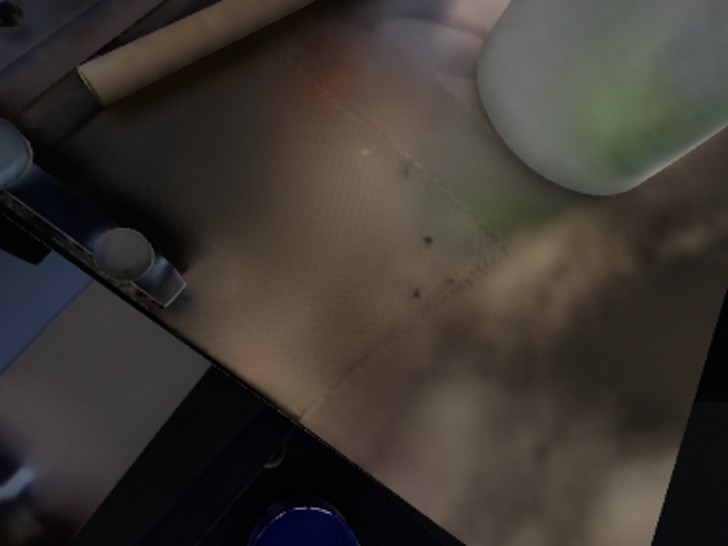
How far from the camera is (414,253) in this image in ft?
0.494

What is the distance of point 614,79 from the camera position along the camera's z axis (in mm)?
138

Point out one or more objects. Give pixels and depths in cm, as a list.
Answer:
- dark clamp block (33, 190): 10.2 cm

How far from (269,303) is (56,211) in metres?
0.065

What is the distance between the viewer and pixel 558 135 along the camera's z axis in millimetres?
161

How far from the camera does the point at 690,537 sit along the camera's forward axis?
1079 mm

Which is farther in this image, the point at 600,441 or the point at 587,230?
the point at 587,230

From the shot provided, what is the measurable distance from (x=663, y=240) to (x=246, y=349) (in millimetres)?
189

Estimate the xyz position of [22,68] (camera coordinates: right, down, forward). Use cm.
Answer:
(-11.1, -6.5, 12.3)

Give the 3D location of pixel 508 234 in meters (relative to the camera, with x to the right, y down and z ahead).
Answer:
(0.058, -0.013, 0.165)

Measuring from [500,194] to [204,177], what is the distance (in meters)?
0.119

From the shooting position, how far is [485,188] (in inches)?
6.67

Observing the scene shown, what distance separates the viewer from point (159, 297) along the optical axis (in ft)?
0.363

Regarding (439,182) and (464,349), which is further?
(439,182)

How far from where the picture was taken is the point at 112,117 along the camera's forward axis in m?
0.137

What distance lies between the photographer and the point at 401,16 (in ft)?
0.620

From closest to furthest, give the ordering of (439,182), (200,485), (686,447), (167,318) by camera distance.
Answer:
(167,318)
(439,182)
(200,485)
(686,447)
